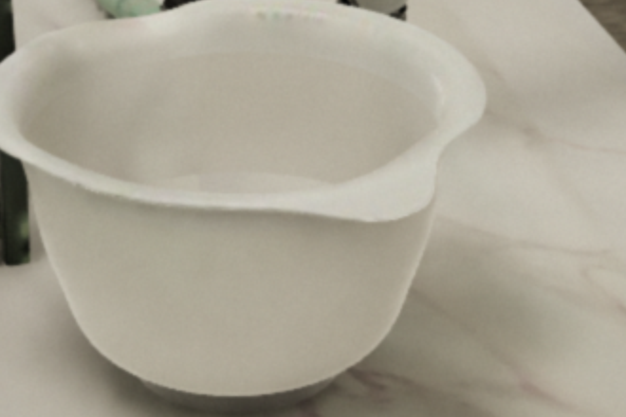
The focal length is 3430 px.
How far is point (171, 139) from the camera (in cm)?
153.7
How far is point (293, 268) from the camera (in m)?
1.386
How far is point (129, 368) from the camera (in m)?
1.440
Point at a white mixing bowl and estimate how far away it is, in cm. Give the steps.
Pixel: (279, 181)
Opposite edges: (57, 276), (471, 64)
Size in pixels = sqrt((471 - 57)^2 + (276 - 64)^2) = 465 px
Physical size: about 19.9 cm
Distance = focal length * physical size / size in pixels = 3430 * 19.9 / 465 = 146.8 cm
